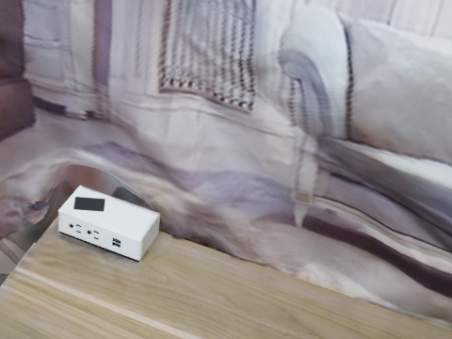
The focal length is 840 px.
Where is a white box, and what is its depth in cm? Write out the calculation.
Location: (110, 217)
Edges: (62, 205), (154, 239)
Size in the image = √((154 − 62)² + (239 − 205)²) = 98 px
Real size ≈ 14.9 cm
Depth = focal length × real size ÷ size in the image = 840 × 14.9 ÷ 98 = 127.7 cm
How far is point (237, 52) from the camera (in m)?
1.074
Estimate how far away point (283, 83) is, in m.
1.065
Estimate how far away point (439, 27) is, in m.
0.936
